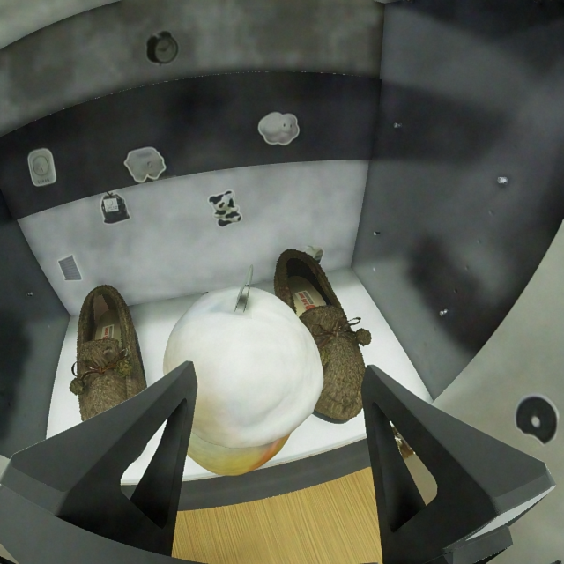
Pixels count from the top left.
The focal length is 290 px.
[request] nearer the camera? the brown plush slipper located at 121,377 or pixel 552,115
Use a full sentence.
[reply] Of the brown plush slipper located at 121,377 and pixel 552,115, the lower depth value goes to pixel 552,115.
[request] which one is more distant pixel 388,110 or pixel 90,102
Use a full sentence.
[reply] Between pixel 388,110 and pixel 90,102, the greater distance from the camera belongs to pixel 388,110.
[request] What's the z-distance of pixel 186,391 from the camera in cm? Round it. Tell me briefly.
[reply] The camera sees pixel 186,391 at a depth of 9 cm.
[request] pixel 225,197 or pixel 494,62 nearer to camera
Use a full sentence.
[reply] When pixel 225,197 and pixel 494,62 are compared by distance to the camera, the closer is pixel 494,62.
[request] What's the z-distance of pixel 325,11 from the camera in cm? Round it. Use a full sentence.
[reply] Seen from the camera, pixel 325,11 lies at a depth of 22 cm.
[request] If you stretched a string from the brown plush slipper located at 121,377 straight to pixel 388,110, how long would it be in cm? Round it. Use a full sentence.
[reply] The distance of the brown plush slipper located at 121,377 from pixel 388,110 is about 44 cm.
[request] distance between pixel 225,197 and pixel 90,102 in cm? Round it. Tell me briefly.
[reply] Between pixel 225,197 and pixel 90,102, the distance is 21 cm.
